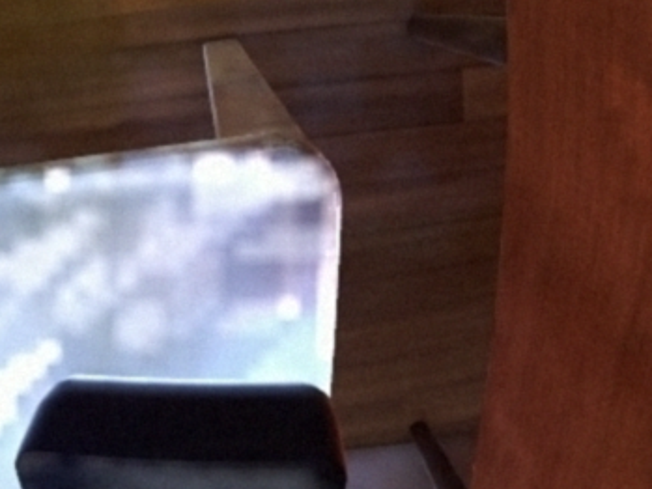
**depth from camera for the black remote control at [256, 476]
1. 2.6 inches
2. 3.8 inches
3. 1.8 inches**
2.

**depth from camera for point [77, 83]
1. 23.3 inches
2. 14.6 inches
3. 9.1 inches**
1.

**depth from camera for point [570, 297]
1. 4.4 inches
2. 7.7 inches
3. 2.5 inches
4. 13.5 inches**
4.

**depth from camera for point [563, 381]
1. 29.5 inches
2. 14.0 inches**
2.

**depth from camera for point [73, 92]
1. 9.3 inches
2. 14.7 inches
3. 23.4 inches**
3.

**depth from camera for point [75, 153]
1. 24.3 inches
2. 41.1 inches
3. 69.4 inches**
1.

